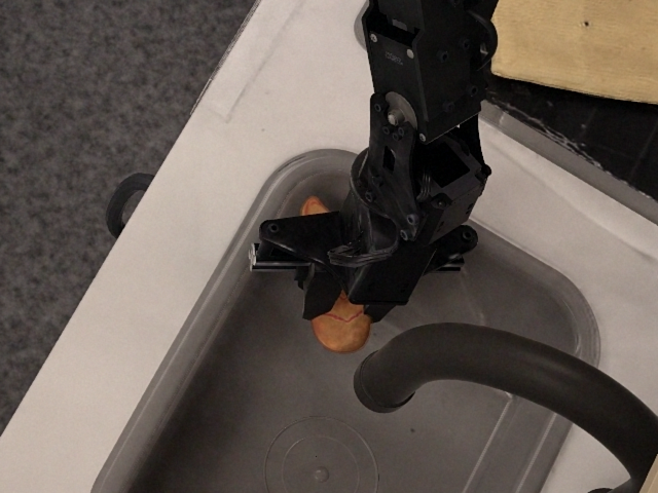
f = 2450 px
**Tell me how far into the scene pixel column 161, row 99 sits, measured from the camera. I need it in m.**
1.86

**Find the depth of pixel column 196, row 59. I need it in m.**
1.88

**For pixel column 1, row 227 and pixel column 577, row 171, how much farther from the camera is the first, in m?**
0.59

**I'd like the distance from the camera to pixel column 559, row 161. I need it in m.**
1.21

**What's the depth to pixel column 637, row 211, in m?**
1.21

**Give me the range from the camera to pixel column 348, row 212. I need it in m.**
1.09

